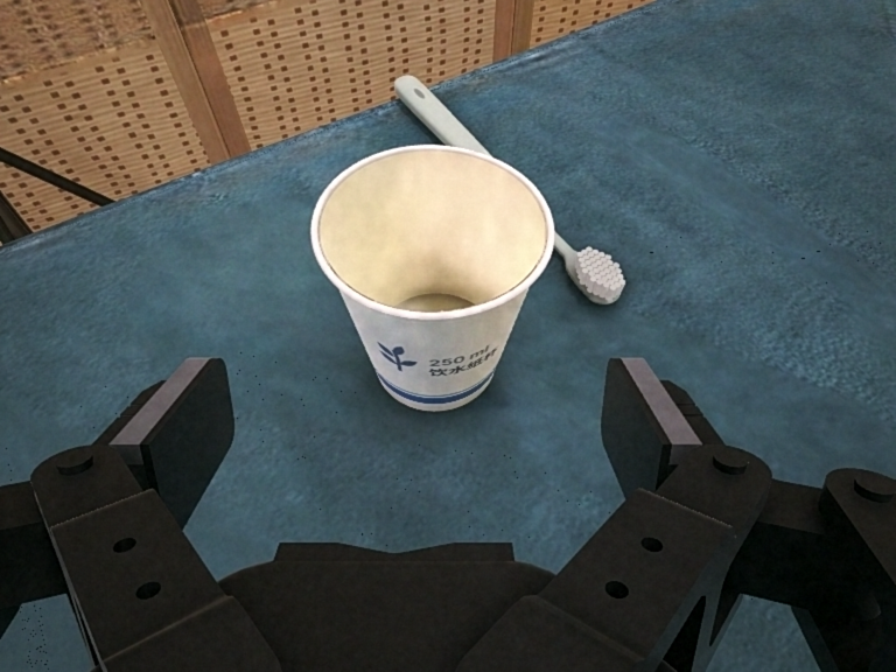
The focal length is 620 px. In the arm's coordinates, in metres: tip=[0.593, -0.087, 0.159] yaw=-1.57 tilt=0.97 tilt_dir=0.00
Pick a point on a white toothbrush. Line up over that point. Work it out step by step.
White toothbrush: pixel (603, 279)
Going straight down, the gripper lands at: (428, 511)
Error right in the picture ≈ 0.075 m
Error up in the picture ≈ 0.098 m
Picture right, in the arm's axes = (cos(yaw), sin(yaw)) = (cos(-1.57), sin(-1.57)) = (0.001, -1.000)
Picture up, in the arm's axes = (-sin(yaw), cos(yaw)) = (1.000, 0.001)
Move = error right × picture right + error up × picture up = 0.075 × (0.001, -1.000) + 0.098 × (1.000, 0.001) = (0.098, -0.075) m
Target = tip + move = (0.593, -0.087) + (0.098, -0.075) = (0.691, -0.162) m
Distance to move = √(0.098² + (-0.075)²) = 0.123 m
Lined up already (within 0.02 m)? 0.123 ≥ 0.02, so no
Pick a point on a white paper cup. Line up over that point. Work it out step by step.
White paper cup: pixel (477, 237)
Going straight down, the gripper lands at: (428, 511)
Error right in the picture ≈ 0.018 m
Error up in the picture ≈ 0.092 m
Picture right, in the arm's axes = (cos(yaw), sin(yaw)) = (cos(-1.57), sin(-1.57)) = (0.001, -1.000)
Picture up, in the arm's axes = (-sin(yaw), cos(yaw)) = (1.000, 0.001)
Move = error right × picture right + error up × picture up = 0.018 × (0.001, -1.000) + 0.092 × (1.000, 0.001) = (0.092, -0.018) m
Target = tip + move = (0.593, -0.087) + (0.092, -0.018) = (0.685, -0.105) m
Distance to move = √(0.092² + (-0.018)²) = 0.094 m
Lined up already (within 0.02 m)? 0.094 ≥ 0.02, so no
